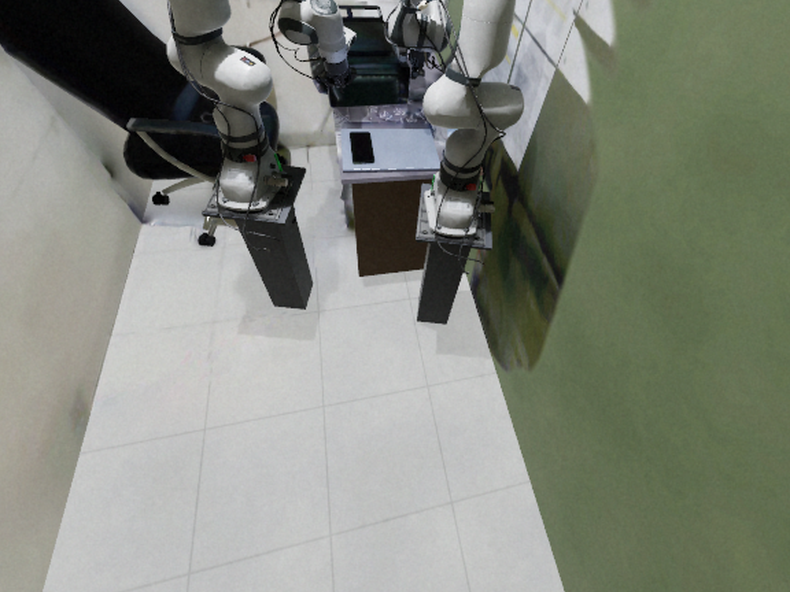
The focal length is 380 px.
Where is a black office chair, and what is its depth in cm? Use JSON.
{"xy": [30, 18], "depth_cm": 117.4}
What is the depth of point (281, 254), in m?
1.328
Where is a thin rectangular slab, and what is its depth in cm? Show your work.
Location: (386, 151)
Edges: (341, 150), (436, 150)
Span in pixels = 436 - 341 = 95 px
Real span ≈ 32.6 cm
Depth = focal length * real span / span in pixels = 380 * 32.6 / 95 = 130.4 cm
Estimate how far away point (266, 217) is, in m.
1.110
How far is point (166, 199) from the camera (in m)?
1.870
